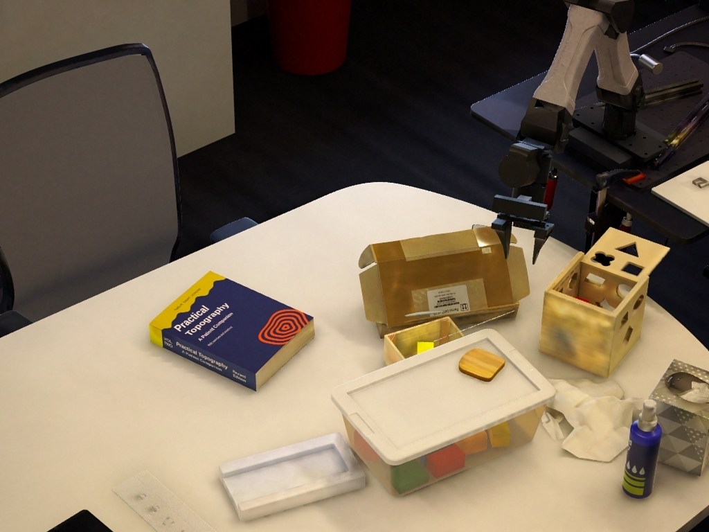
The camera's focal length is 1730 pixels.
the blue book width estimate - 0.25 metres.
the blue spray bottle seen at x=640, y=474 measured width - 0.05 metres.
the white tray measured length - 0.22 metres.
